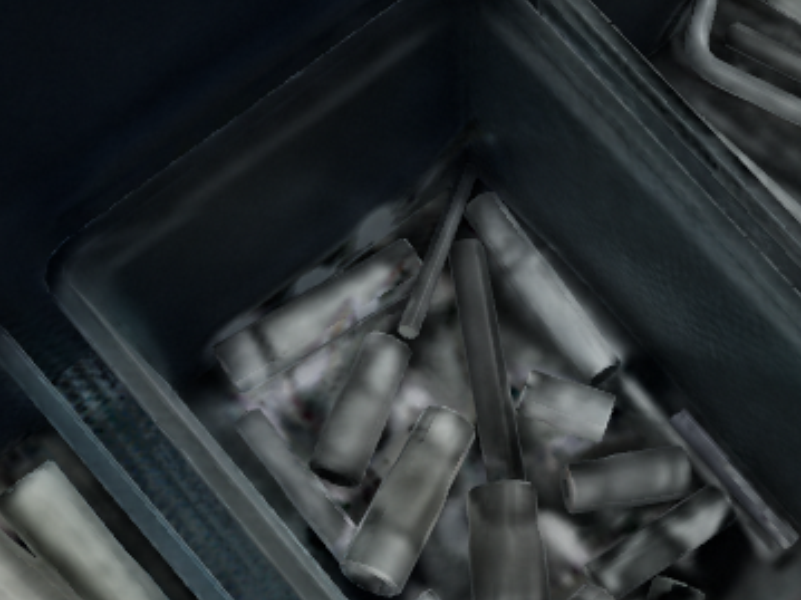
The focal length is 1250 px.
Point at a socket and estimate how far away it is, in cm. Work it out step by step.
Location: (384, 527)
Endpoints: (364, 588), (453, 410)
Apparent size = √((453 - 364)² + (588 - 410)²) = 199 px
Physical size ≈ 5.1 cm
Distance = focal length × physical size / apparent size = 1250 × 5.1 / 199 = 32.0 cm
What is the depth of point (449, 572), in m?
0.33
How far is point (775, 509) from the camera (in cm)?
34.0
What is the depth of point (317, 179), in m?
0.31
